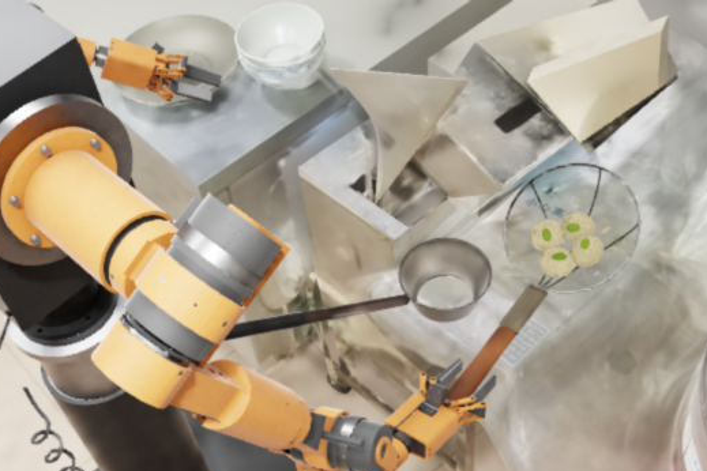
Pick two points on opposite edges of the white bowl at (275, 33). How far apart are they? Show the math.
Actual size ≈ 16.7 cm
Opposite edges: (237, 46), (323, 24)
Size in the image = √((323 − 237)² + (46 − 24)²) = 89 px
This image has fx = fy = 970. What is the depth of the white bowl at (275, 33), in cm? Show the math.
Distance = focal length × actual size / size in the image = 970 × 16.7 / 89 = 182.0 cm
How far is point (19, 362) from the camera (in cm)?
258.6
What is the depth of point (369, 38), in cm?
193.8
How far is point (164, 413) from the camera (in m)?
1.406
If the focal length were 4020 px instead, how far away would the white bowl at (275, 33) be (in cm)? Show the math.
Distance = focal length × actual size / size in the image = 4020 × 16.7 / 89 = 754.3 cm
